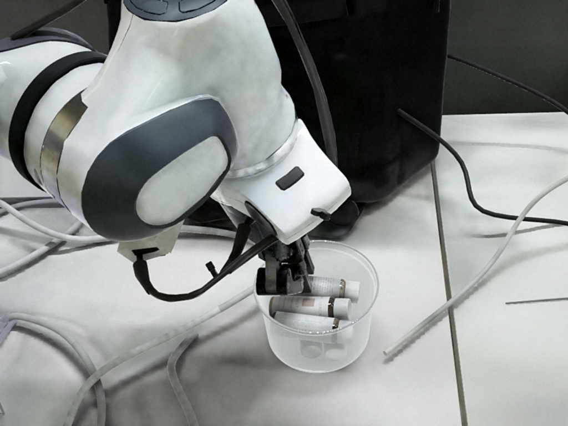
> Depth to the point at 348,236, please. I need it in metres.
0.880 meters
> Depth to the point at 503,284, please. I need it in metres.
0.812 meters
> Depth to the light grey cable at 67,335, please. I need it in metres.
0.771 meters
